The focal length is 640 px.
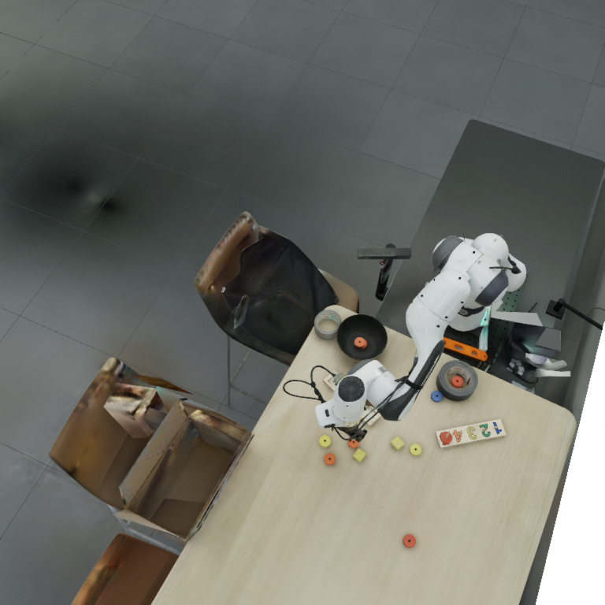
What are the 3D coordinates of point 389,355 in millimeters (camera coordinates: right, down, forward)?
(296, 181, 2164)

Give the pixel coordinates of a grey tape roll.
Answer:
[442, 376]

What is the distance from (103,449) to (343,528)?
34.45 inches

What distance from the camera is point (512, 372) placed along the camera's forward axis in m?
2.225

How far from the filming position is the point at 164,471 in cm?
206.3

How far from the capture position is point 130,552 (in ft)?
6.302

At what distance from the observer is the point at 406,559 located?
184.2 centimetres

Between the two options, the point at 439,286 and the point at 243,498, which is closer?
the point at 439,286

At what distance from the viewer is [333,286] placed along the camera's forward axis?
2592 mm

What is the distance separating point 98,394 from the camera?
2.132 meters

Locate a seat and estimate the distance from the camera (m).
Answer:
[209, 291], 2.371 m

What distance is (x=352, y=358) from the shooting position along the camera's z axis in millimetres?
2098

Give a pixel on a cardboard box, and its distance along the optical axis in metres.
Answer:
[216,446], 2.241 metres

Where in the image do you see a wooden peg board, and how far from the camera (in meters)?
(460, 439), 2.007 meters

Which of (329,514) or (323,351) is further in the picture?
(323,351)

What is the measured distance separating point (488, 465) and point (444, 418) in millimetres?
193

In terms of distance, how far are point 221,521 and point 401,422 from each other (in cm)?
63.6

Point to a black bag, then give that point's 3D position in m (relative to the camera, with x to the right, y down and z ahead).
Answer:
(278, 294), at (-0.090, -0.031, 2.388)

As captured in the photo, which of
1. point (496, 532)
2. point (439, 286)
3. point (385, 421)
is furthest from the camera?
point (385, 421)

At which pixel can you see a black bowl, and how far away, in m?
(348, 335), 2.195 m

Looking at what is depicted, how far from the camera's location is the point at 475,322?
223.2cm

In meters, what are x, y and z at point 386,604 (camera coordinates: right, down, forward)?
(0.235, 0.846, 1.784)

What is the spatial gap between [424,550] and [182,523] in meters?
0.807
